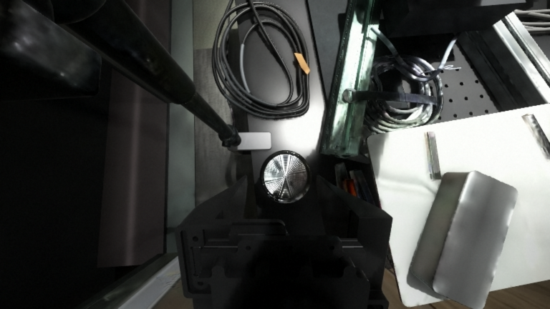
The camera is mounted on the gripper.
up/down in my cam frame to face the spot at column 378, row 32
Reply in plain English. That's a move up.
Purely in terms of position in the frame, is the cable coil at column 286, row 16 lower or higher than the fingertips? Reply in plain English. In the frame, the cable coil at column 286, row 16 appears higher than the fingertips.
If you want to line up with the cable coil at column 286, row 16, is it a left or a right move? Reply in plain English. Right, as far as I can tell.
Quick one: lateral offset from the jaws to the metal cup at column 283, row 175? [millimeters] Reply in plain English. Close to 3 mm right.
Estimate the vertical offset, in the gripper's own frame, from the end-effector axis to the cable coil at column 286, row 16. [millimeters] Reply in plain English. You'd move 242 mm up.
